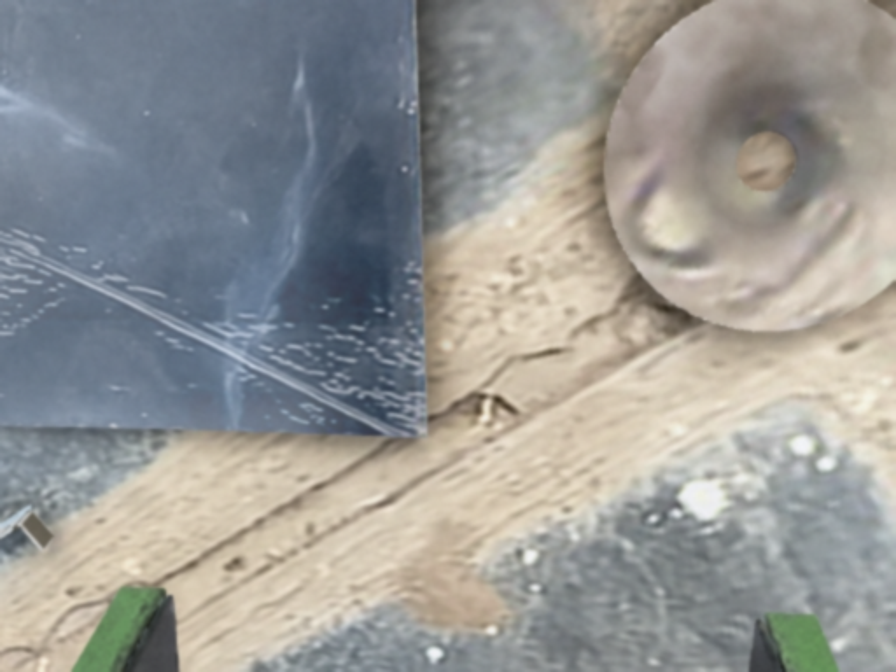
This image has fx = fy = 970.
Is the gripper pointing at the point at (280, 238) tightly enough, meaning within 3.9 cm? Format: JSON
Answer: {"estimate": false}
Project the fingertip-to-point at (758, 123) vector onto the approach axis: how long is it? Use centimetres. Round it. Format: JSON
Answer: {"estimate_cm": 17}
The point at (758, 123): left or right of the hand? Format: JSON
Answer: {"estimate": "right"}
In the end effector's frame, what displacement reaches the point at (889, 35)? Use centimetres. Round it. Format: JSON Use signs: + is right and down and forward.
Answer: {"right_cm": 11, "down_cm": -8, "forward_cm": 16}
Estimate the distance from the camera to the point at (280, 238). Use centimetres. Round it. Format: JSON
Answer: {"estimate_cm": 30}
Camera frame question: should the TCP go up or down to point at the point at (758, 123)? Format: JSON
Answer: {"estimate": "up"}
